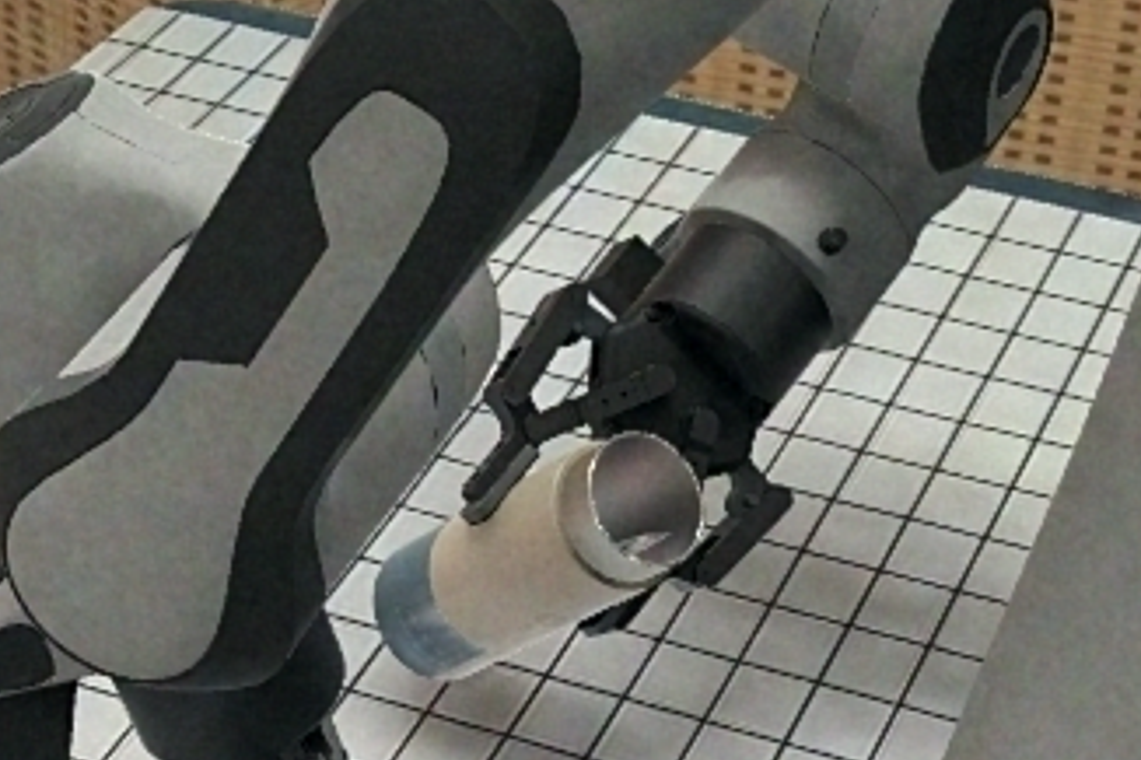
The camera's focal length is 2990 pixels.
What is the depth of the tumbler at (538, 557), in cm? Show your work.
Actual span ≈ 5.9 cm
Edges: (507, 494), (572, 623)
Span in the image = √((572 - 507)² + (623 - 494)²) = 144 px
Distance = focal length × actual span / span in the image = 2990 × 5.9 / 144 = 122.5 cm
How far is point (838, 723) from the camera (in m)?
1.332
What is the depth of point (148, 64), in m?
1.808
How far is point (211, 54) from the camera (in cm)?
182.0
